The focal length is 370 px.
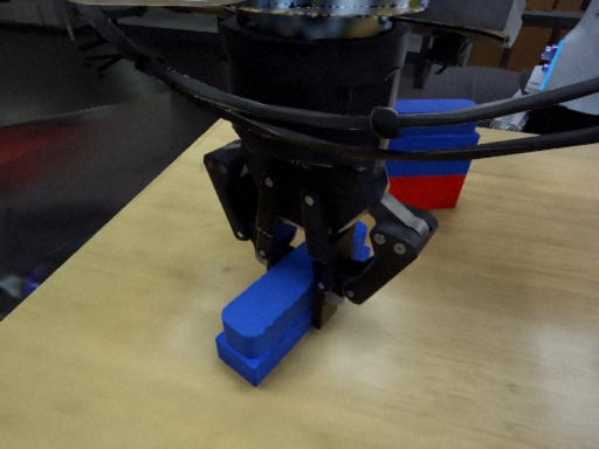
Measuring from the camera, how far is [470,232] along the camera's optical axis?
1.098 ft

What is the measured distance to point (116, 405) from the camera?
8.11 inches

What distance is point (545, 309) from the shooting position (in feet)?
0.879

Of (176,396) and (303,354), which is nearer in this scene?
(176,396)

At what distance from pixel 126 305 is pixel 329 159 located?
190 mm

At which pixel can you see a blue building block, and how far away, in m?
[248,351], 0.201 m

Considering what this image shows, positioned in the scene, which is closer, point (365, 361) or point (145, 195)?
point (365, 361)

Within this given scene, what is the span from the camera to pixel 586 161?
1.462 feet

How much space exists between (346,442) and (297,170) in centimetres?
14.3

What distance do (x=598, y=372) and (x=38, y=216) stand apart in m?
1.862

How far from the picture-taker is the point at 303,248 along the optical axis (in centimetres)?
24.7

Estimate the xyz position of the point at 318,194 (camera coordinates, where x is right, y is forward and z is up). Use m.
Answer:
(0.009, 0.175, 0.014)

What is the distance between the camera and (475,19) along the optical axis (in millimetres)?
168

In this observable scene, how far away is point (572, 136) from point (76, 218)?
179.5 centimetres

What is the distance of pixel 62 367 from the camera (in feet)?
0.729

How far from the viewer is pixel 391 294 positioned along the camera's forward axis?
27.5 centimetres

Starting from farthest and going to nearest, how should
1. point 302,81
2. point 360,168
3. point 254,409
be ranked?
point 254,409 > point 360,168 > point 302,81

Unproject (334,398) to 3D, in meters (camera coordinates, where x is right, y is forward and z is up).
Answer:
(0.020, 0.213, -0.099)
